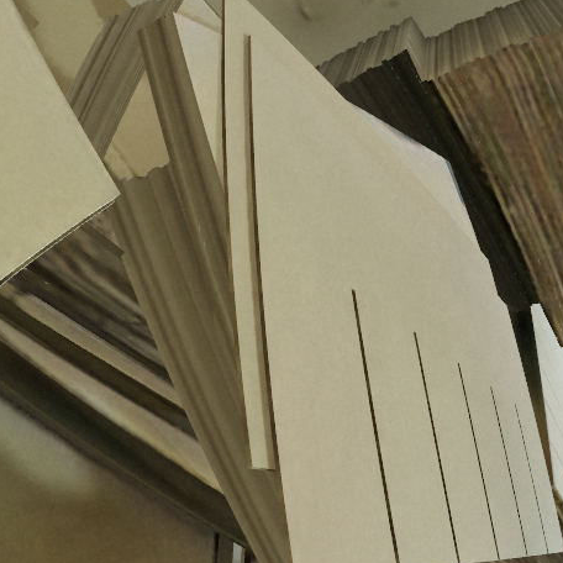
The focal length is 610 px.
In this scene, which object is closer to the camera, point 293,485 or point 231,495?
point 293,485

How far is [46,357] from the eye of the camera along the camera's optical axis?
0.280m

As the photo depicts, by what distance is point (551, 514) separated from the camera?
36.1 cm

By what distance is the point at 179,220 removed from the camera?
0.200 m

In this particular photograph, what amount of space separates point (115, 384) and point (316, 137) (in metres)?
0.148

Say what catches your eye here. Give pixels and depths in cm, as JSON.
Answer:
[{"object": "slotted cardboard sheet", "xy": [342, 290], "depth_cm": 21.7}]

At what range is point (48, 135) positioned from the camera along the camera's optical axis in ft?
0.478

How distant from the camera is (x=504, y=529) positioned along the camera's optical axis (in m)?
0.269

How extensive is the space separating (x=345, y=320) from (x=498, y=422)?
0.542 ft

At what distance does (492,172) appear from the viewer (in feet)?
1.755

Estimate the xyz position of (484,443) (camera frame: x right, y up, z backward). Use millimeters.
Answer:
(103, -82, -289)

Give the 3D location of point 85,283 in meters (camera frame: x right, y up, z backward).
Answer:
(-0.074, 0.001, -0.223)

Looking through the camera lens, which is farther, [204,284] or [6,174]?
[204,284]

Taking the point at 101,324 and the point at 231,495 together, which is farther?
the point at 101,324

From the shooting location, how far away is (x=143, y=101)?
25.0 cm

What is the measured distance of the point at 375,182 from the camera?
294mm

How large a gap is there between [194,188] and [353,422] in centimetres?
8.9

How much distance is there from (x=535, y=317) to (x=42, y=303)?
609mm
